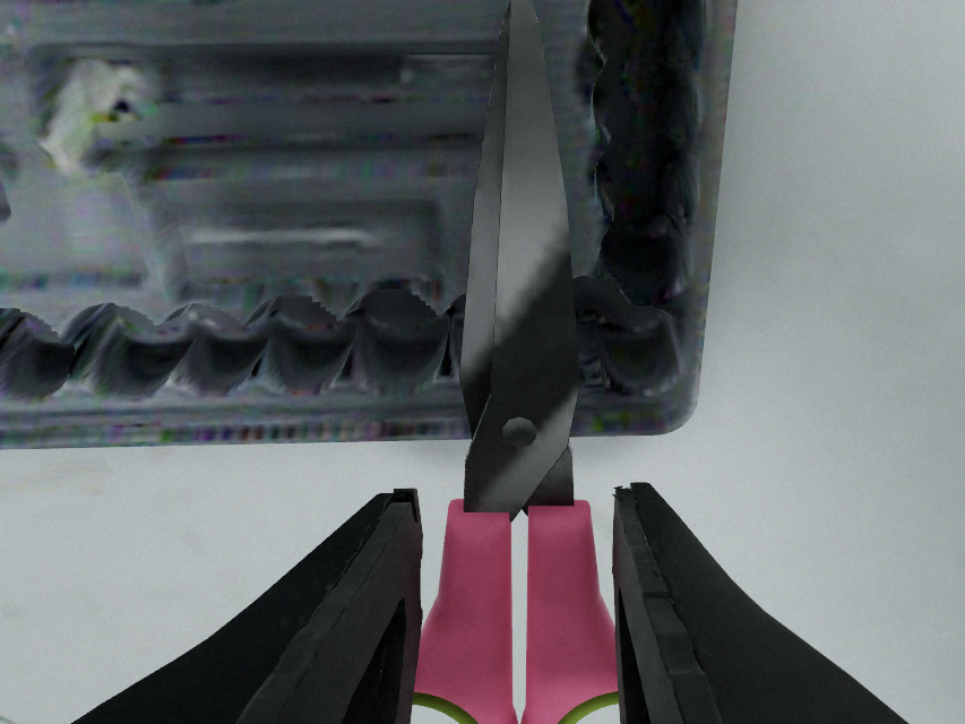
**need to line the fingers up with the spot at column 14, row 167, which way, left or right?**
Left.

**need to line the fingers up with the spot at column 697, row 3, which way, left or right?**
Right.

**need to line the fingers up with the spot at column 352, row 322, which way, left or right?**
Left.

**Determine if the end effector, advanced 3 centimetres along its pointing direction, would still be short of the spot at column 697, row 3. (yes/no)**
Yes.

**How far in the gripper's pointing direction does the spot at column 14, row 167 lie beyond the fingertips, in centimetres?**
5.4 centimetres.

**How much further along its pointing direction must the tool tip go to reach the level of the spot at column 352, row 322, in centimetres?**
6.4 centimetres.

